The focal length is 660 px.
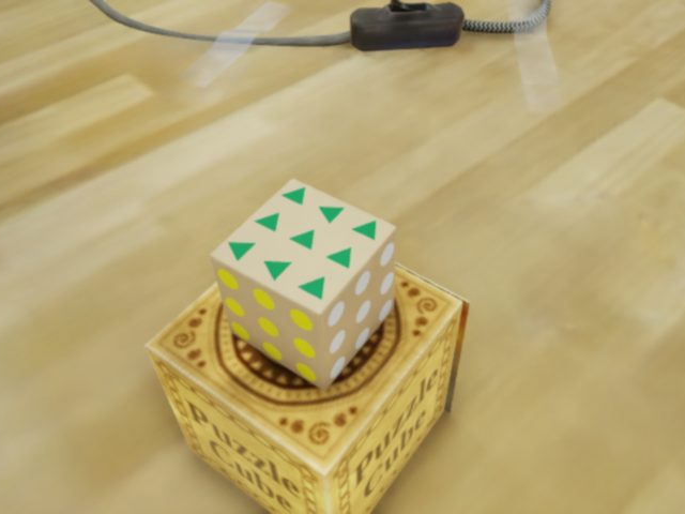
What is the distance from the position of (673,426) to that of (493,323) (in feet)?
0.218

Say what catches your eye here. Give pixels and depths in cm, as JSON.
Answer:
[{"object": "black switch", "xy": [368, 28], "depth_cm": 34.7}]

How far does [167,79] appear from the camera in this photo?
0.346 meters

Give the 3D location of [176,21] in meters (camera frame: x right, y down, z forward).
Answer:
(-0.096, -0.135, 0.386)

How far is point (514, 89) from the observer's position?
13.16 inches

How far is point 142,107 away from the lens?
330mm

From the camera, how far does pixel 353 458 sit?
15.3cm

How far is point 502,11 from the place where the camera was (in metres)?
0.387

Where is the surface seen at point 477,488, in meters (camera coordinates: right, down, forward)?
(0.041, 0.070, 0.197)

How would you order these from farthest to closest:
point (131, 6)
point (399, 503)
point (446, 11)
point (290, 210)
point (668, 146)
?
point (131, 6) > point (446, 11) > point (668, 146) > point (399, 503) > point (290, 210)

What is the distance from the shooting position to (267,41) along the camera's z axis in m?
0.366

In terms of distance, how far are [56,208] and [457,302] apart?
191mm

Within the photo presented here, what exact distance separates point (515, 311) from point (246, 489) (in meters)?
0.113

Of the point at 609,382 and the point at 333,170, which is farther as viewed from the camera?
the point at 333,170

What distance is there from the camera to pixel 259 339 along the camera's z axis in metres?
0.157

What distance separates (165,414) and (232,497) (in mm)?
37

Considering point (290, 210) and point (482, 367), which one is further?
point (482, 367)

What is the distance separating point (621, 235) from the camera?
0.265 meters
